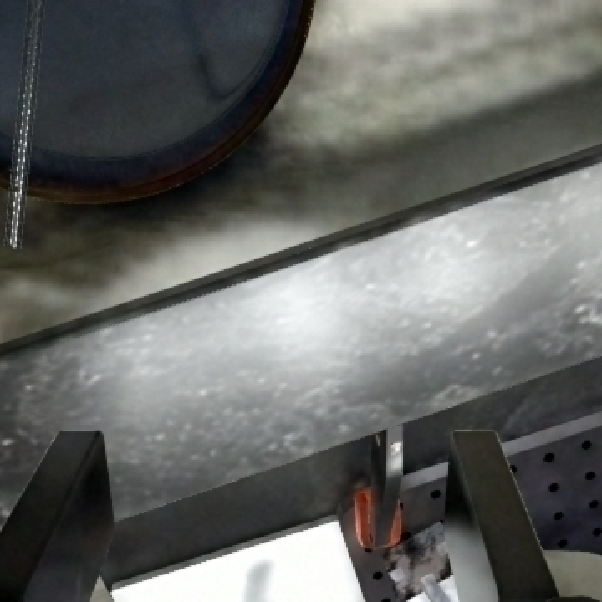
The clear straw - right of the hand or not? Write 1 for yes and 0 for no.
0

The point at (x=581, y=393) - right of the hand or not? Write 1 for yes and 0 for no.
1

By how much should the gripper move forward to bring its tips level with the clear straw?
24cm

How far is the clear straw from the tool's pointing line, up or down, in the wrist camera image?
up by 5cm

How much further along its pointing direction must the tool tip go to reach the level of the point at (x=581, y=393)?
31cm

